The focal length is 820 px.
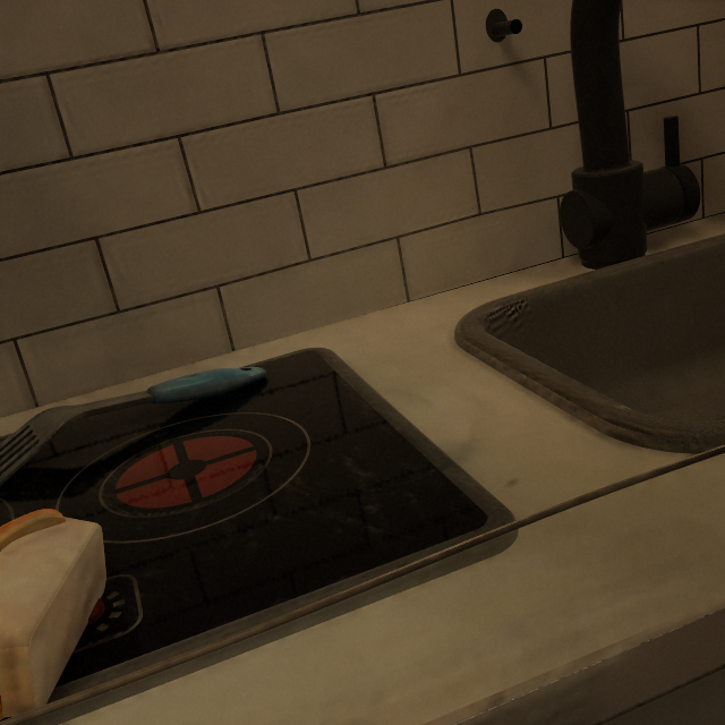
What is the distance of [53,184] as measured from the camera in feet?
1.221

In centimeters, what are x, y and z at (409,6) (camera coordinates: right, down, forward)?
(2.3, -17.6, 40.2)

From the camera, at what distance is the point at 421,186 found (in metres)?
0.432

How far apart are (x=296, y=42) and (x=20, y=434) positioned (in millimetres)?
219

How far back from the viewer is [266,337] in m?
0.427

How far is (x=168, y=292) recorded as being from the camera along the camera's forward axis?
40.4 centimetres

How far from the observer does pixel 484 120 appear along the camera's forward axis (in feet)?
1.420

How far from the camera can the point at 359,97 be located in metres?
0.407

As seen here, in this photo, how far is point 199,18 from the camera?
0.373 m

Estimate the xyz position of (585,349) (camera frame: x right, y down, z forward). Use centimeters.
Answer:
(11.4, -0.7, 41.8)

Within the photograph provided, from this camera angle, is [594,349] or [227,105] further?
[594,349]

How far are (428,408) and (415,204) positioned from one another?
155mm

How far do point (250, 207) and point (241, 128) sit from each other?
3.8cm

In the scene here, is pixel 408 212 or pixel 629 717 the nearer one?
pixel 629 717

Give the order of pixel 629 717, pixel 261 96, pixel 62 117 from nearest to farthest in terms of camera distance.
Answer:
1. pixel 629 717
2. pixel 62 117
3. pixel 261 96

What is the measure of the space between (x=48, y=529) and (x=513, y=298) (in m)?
0.257

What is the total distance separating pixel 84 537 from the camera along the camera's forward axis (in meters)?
0.216
